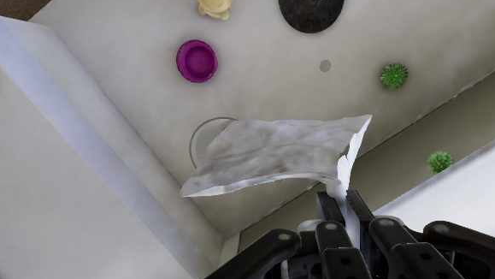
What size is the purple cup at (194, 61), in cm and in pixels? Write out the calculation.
Real size ≈ 5.8 cm
Opposite edges: (178, 70), (214, 52)
Apparent size = sqrt((214 - 178)^2 + (70 - 52)^2) = 40 px
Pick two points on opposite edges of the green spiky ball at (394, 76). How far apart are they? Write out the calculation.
Real size ≈ 4.1 cm
Opposite edges: (382, 76), (408, 76)
Apparent size = 408 - 382 = 26 px
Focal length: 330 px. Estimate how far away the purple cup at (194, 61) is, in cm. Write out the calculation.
Depth = focal length * real size / apparent size = 330 * 5.8 / 40 = 47.9 cm
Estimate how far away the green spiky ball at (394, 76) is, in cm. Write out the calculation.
Depth = focal length * real size / apparent size = 330 * 4.1 / 26 = 52.0 cm
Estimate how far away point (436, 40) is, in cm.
50.9
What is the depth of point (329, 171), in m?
0.178
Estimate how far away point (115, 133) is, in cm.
47.9
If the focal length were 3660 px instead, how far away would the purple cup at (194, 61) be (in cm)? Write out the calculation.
Depth = focal length * real size / apparent size = 3660 * 5.8 / 40 = 530.7 cm
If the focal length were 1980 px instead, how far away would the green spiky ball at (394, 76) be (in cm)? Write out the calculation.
Depth = focal length * real size / apparent size = 1980 * 4.1 / 26 = 312.2 cm
